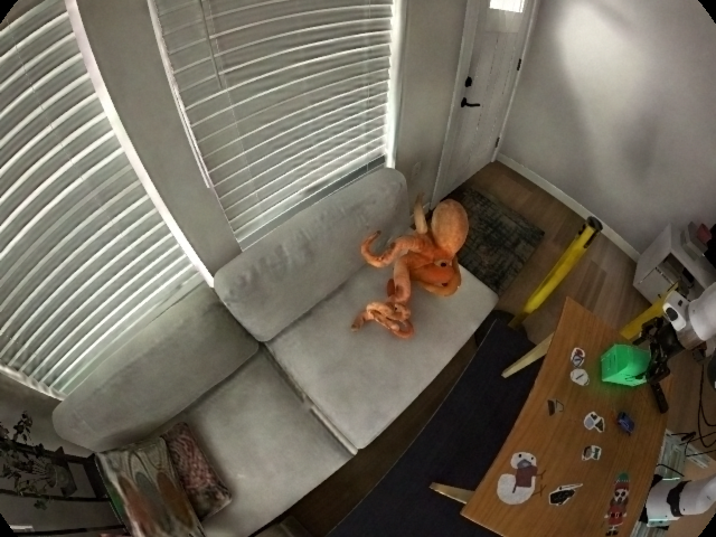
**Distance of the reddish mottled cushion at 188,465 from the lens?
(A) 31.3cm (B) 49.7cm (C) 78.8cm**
C

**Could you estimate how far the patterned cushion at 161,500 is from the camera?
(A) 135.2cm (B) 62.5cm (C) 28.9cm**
B

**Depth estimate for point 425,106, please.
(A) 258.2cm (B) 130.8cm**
B

